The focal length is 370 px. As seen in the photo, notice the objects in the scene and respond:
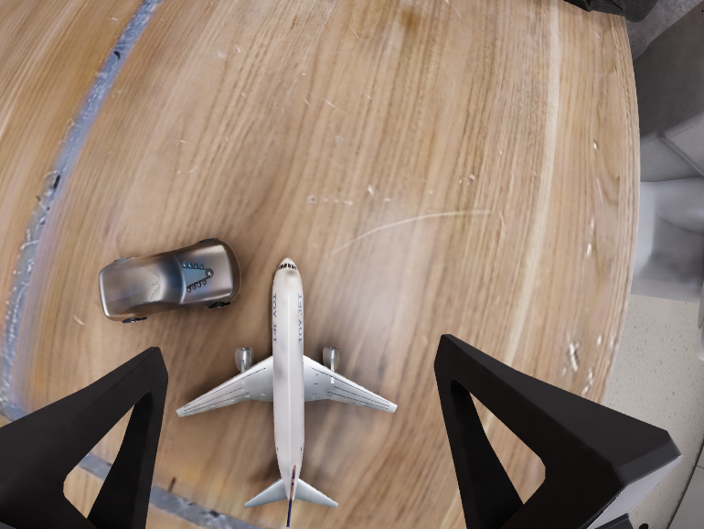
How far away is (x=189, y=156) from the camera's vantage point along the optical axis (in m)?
0.221

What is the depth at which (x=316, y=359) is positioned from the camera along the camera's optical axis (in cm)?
22.1

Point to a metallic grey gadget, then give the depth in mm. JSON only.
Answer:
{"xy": [166, 283], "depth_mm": 191}

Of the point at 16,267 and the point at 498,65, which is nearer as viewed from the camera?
the point at 16,267

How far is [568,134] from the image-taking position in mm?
262

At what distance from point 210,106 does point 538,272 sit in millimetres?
257

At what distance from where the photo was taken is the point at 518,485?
23.1 cm

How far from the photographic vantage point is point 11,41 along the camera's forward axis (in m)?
0.206

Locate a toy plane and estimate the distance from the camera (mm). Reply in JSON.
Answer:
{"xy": [289, 382], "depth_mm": 193}

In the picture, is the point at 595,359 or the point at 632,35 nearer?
the point at 595,359

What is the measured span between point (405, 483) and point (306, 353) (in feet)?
0.374

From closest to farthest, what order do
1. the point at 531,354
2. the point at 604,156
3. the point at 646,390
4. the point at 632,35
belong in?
the point at 531,354 < the point at 604,156 < the point at 632,35 < the point at 646,390

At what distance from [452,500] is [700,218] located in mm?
534

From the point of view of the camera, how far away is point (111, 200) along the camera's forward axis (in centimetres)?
21.1

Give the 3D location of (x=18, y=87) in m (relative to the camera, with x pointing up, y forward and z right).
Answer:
(0.158, 0.205, -0.287)

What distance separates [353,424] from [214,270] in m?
0.127

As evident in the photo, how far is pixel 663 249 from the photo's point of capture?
0.439 meters

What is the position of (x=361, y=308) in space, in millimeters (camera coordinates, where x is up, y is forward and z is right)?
(-27, 227, 6)

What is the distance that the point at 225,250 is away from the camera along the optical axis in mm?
205
